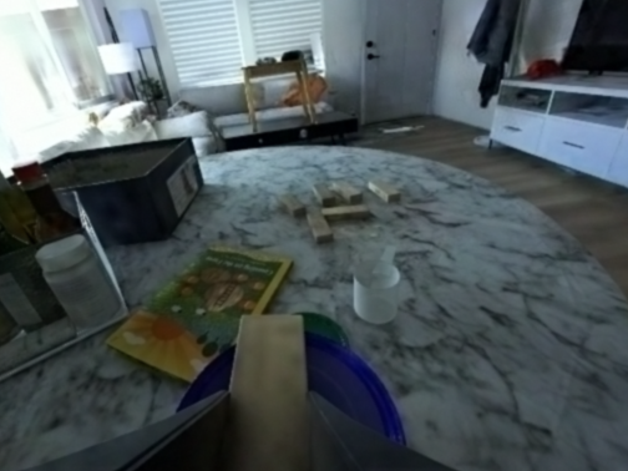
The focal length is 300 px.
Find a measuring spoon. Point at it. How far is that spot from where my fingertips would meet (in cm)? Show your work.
Where the fingertips would meet: pixel (266, 402), depth ≈ 9.4 cm
Measuring spoon: pixel (369, 302), depth ≈ 29.4 cm
Ahead = object depth − fingertip depth = 29.4 − 9.4 = 20.0 cm
Right of the fingertips ≈ 8.9 cm
Down from the fingertips ≈ 2.4 cm
Straight-line distance = √(ahead² + right² + down²) = √(20.0² + 8.9² + 2.4²) = 22.0 cm
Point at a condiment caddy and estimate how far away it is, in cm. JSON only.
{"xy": [11, 324], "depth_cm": 28.9}
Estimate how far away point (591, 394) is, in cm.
22.8
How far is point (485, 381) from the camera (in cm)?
24.5
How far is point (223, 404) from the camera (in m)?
0.082
